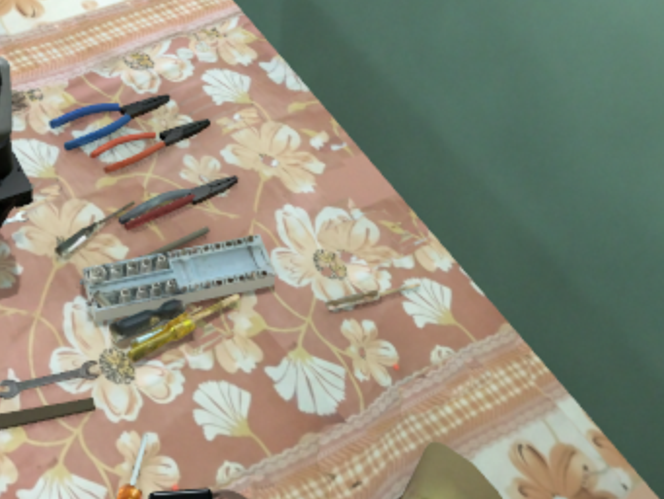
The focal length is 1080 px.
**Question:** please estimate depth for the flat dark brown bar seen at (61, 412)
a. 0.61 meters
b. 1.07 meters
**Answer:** b

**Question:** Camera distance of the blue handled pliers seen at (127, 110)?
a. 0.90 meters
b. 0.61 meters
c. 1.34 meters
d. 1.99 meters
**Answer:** c

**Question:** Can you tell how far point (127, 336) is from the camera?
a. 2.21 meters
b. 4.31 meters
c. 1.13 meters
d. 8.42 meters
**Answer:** c

